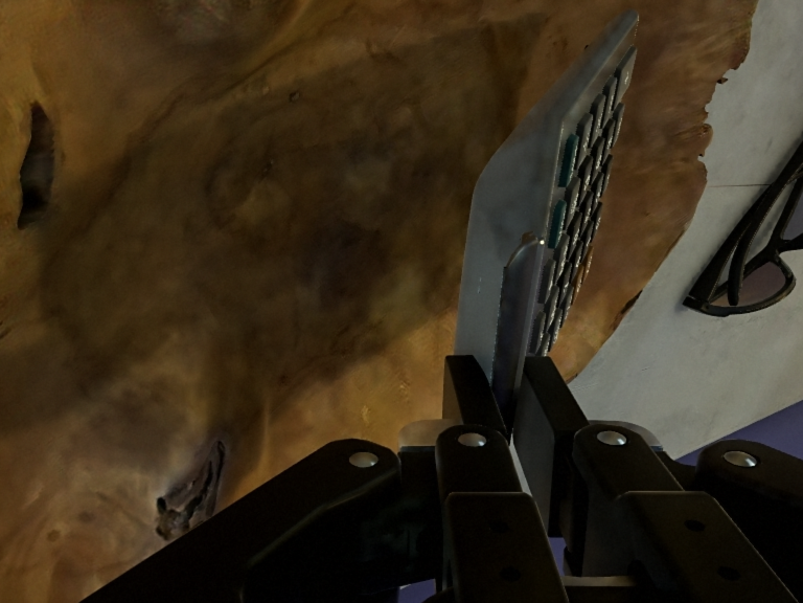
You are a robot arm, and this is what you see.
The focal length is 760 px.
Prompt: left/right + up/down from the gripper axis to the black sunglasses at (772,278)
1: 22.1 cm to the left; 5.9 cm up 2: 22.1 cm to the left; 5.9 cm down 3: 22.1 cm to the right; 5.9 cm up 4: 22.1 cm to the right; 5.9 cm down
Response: 4

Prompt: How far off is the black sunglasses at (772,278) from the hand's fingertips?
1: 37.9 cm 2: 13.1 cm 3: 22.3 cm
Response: 1

